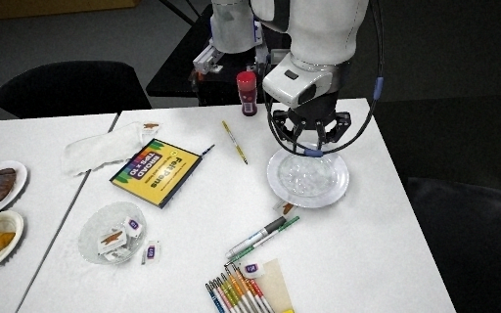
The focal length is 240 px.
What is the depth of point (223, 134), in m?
0.69
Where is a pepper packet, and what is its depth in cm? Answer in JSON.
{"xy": [282, 205], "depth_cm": 53.2}
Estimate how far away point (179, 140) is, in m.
0.69
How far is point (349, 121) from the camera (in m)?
0.42
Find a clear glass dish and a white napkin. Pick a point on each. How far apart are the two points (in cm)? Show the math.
Clear glass dish: at (291, 175), depth ~ 54.9 cm
White napkin: at (73, 163), depth ~ 65.8 cm
Offset in the image plane ~ 56.6 cm
Depth offset = 65.8 - 54.9 = 10.9 cm
Straight-line distance = sqrt(offset in the image plane**2 + depth offset**2) = sqrt(56.6**2 + 10.9**2) = 57.6 cm
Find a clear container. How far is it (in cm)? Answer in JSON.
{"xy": [105, 218], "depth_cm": 51.5}
